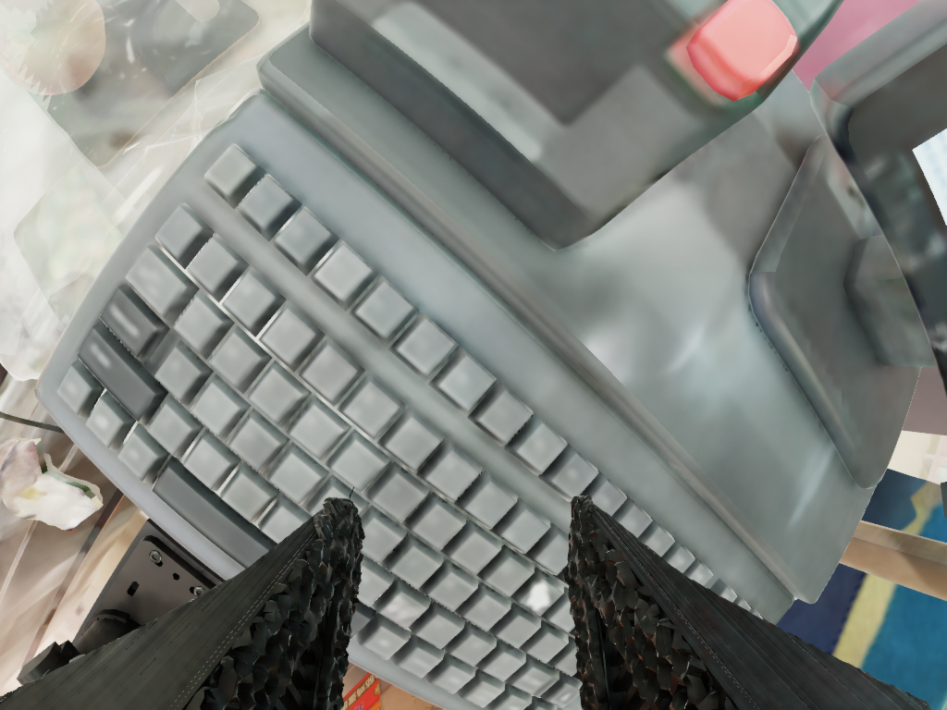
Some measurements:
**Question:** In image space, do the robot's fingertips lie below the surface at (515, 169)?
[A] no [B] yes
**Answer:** [B]

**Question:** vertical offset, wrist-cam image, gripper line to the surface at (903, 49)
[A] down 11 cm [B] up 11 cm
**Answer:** [B]

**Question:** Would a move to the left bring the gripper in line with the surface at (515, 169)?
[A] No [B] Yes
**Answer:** [A]

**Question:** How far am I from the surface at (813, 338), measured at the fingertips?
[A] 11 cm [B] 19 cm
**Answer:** [B]

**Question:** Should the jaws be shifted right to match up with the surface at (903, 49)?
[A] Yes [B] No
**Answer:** [A]

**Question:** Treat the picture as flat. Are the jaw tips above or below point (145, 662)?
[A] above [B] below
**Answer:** [A]

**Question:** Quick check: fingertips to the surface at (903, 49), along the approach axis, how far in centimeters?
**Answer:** 1 cm

